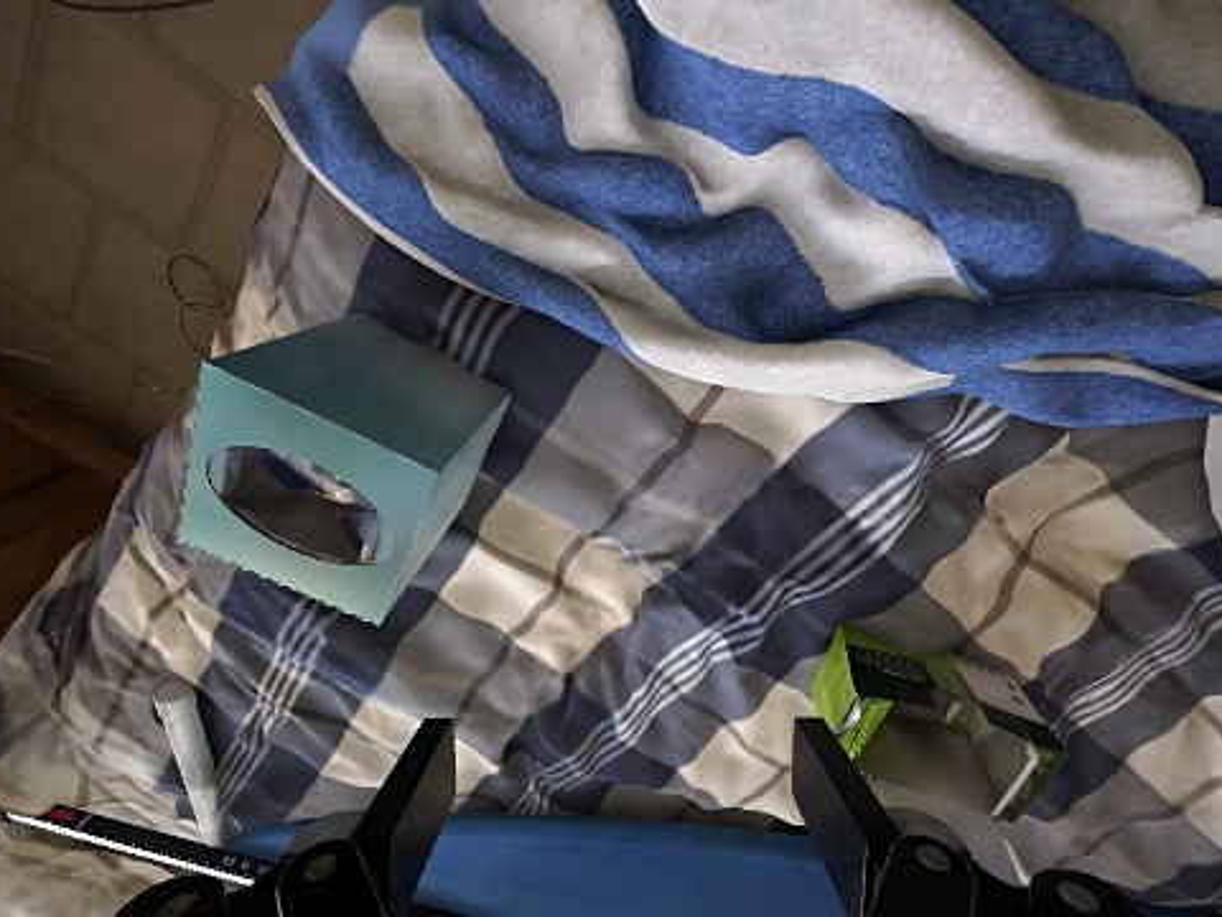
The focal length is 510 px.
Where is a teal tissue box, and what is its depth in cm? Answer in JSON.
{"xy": [385, 454], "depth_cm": 23.3}
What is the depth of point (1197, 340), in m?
0.246
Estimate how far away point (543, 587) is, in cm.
43.8
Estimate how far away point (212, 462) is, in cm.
24.5
